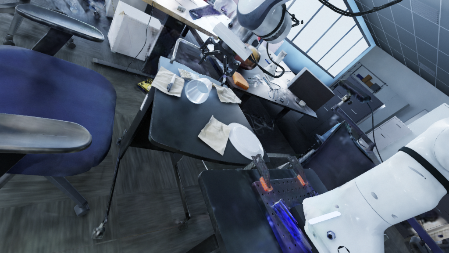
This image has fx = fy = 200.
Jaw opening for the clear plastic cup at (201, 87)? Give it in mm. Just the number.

96

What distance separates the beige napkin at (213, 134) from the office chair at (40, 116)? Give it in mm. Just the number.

551

